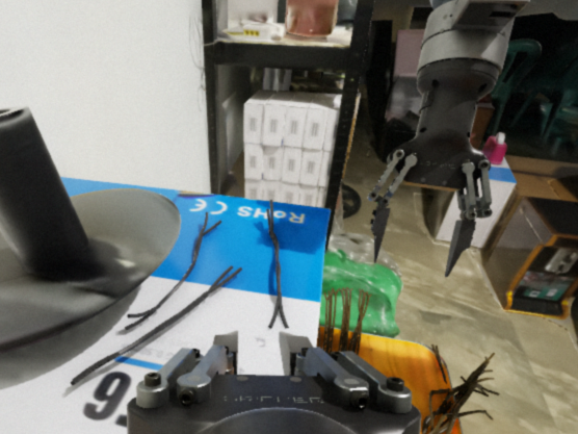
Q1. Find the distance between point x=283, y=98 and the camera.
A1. 1128 mm

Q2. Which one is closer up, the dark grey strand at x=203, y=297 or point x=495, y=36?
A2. the dark grey strand at x=203, y=297

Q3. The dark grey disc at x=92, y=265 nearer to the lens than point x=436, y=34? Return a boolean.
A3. true

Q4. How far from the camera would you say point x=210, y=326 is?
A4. 283 mm

